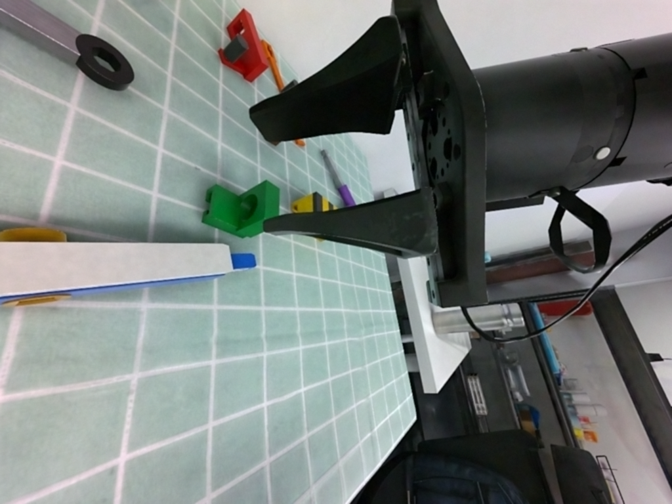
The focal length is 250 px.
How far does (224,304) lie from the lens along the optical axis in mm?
197

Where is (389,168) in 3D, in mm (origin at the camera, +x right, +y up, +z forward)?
(154, 241, 709)

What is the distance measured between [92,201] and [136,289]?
5.7 cm

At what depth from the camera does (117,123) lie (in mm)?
167

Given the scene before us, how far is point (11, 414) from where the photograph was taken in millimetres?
102

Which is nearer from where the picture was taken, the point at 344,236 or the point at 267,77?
the point at 344,236

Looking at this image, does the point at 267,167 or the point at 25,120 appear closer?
the point at 25,120

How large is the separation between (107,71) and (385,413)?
18.21 inches

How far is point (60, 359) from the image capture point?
11.7 centimetres

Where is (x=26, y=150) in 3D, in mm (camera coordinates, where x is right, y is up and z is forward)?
(-161, 53, 128)

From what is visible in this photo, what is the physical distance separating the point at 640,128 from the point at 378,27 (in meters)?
0.101

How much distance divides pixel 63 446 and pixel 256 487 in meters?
0.126

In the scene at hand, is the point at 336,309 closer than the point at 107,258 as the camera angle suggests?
No

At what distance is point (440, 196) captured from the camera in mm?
106

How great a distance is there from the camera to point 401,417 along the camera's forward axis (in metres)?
0.409

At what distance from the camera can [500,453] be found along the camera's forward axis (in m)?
1.117

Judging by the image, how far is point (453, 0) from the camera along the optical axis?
13.94 inches
